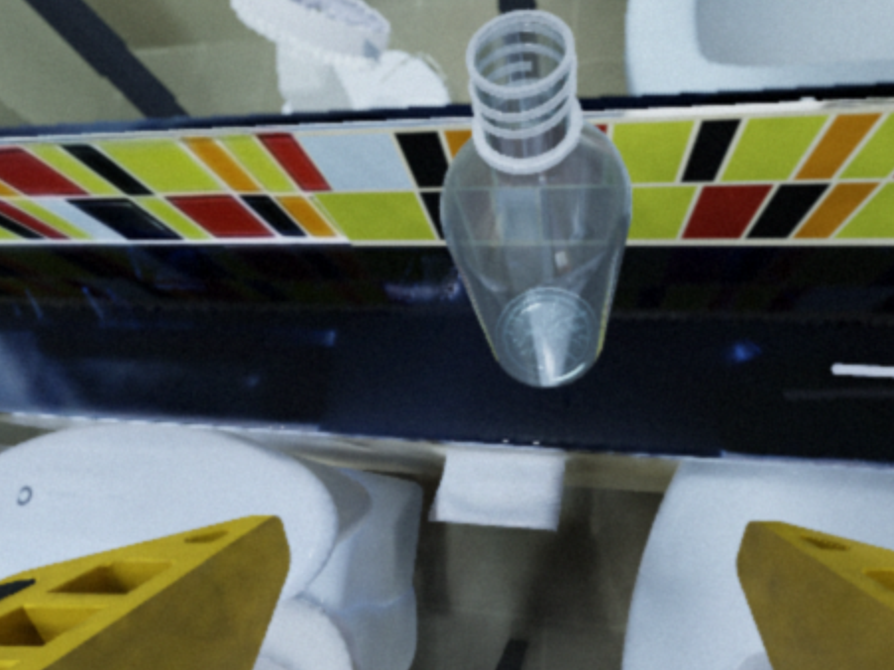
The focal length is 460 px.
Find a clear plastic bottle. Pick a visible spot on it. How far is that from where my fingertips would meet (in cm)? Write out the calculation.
Where the fingertips would meet: at (512, 542), depth ≈ 9.5 cm
Clear plastic bottle: at (550, 181), depth ≈ 12.7 cm
Ahead = object depth - fingertip depth = 12.7 - 9.5 = 3.2 cm
Right of the fingertips ≈ 1.2 cm
Down from the fingertips ≈ -8.9 cm
Distance = √(ahead² + right² + down²) = √(3.2² + 1.2² + (-8.9)²) = 9.5 cm
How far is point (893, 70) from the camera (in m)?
0.160
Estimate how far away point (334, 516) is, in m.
0.435
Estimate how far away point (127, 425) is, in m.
0.479
